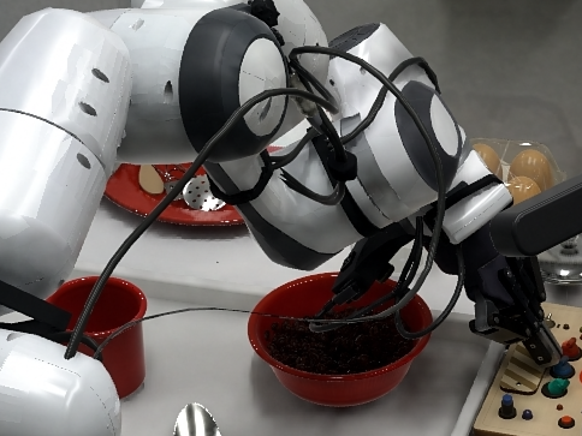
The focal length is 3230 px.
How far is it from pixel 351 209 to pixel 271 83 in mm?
384

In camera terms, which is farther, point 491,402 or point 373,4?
point 373,4

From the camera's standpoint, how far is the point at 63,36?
7.052 feet

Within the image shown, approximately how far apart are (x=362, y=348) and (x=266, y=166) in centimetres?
35.6

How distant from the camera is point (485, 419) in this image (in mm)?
2757

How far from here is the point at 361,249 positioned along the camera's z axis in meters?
2.74

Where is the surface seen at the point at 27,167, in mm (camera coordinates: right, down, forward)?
(-171, -33, 2089)

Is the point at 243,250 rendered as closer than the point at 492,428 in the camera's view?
No

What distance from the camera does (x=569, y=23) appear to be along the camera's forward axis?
3912 mm

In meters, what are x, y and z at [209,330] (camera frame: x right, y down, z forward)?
(-0.074, 0.102, 2.924)

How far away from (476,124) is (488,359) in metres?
1.23

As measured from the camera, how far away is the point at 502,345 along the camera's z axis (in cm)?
284.1

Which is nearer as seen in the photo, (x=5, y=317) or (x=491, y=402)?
(x=491, y=402)

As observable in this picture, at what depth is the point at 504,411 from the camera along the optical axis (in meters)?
2.76

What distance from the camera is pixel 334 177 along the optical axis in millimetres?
2358

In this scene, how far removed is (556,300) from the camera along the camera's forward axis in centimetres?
292.2

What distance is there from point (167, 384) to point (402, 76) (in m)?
0.40
